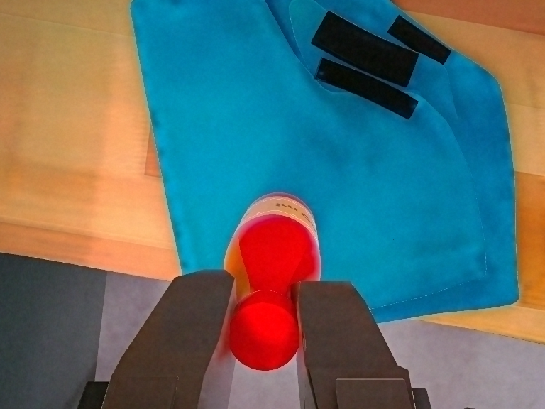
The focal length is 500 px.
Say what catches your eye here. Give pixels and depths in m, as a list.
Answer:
- red bottle (285, 251): 0.141 m

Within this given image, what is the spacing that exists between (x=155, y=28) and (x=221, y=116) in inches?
1.74

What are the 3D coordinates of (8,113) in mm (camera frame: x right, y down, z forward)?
(-116, -40, 221)

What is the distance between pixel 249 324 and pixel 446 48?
0.497 ft

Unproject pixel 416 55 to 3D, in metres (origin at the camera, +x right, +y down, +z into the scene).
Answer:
(0.059, -0.061, 0.202)

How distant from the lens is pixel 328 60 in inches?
7.87

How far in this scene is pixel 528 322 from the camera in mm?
234

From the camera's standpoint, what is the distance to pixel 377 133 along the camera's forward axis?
210 mm

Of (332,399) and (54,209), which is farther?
(54,209)

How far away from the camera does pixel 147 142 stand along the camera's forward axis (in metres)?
0.223

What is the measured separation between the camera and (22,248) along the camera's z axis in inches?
9.13

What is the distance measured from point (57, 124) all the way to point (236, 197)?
0.283ft

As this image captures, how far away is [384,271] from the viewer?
22.0 centimetres

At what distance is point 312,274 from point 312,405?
0.184ft

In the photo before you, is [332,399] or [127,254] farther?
[127,254]

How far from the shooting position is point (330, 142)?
21.0cm

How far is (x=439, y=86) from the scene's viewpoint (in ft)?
0.684

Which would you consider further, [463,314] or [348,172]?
[463,314]
